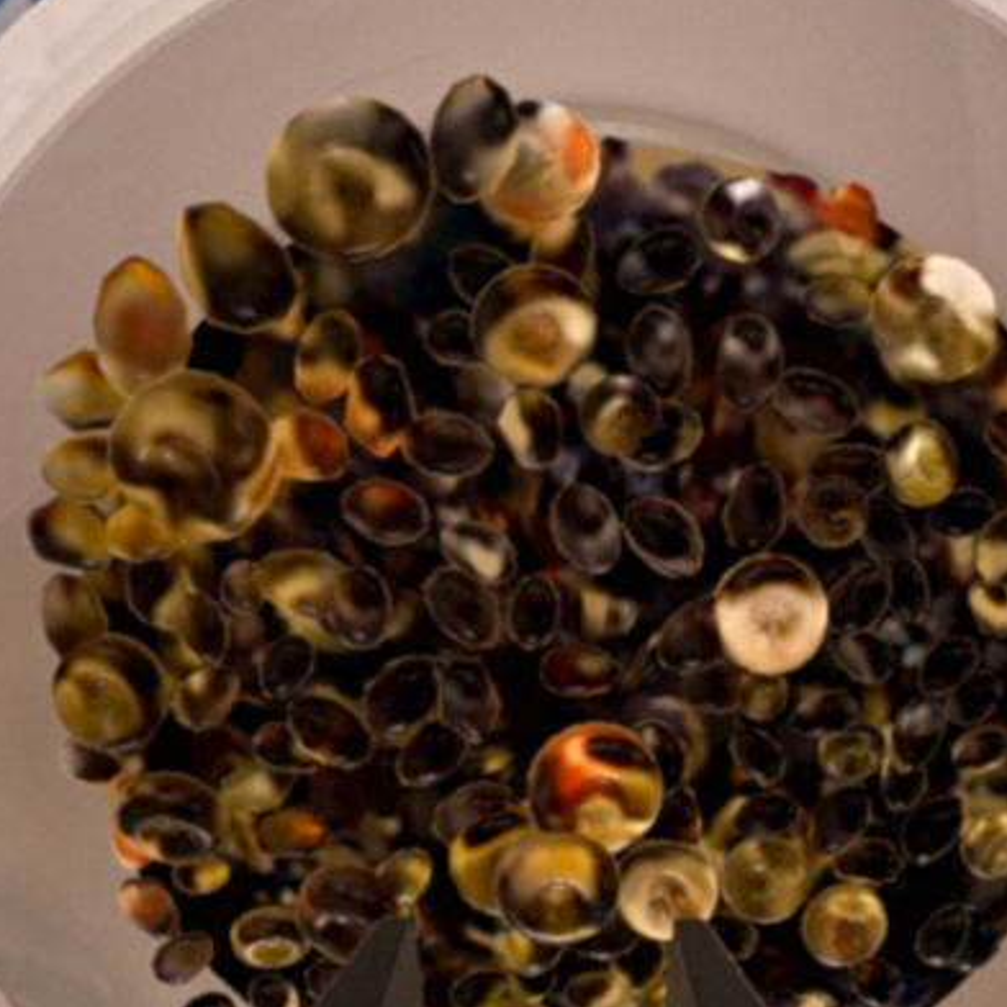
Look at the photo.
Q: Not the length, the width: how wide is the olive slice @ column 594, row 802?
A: 0.7 inches
